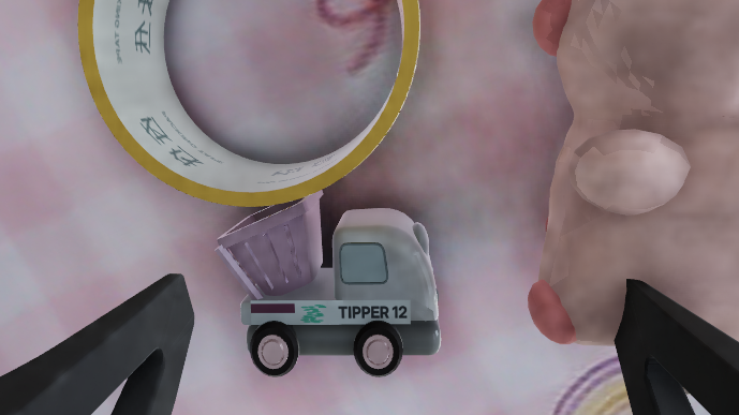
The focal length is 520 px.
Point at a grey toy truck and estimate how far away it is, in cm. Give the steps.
Location: (382, 251)
Opposite edges: (241, 317), (429, 259)
Apparent size = √((429 - 241)² + (317 - 259)²) = 197 px
Physical size ≈ 5.4 cm
Depth = focal length · physical size / apparent size = 520 · 5.4 / 197 = 14.3 cm
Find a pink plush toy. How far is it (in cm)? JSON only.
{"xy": [734, 126], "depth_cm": 9.6}
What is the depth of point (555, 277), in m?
0.114
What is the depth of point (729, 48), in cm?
9.1
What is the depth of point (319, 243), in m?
0.161
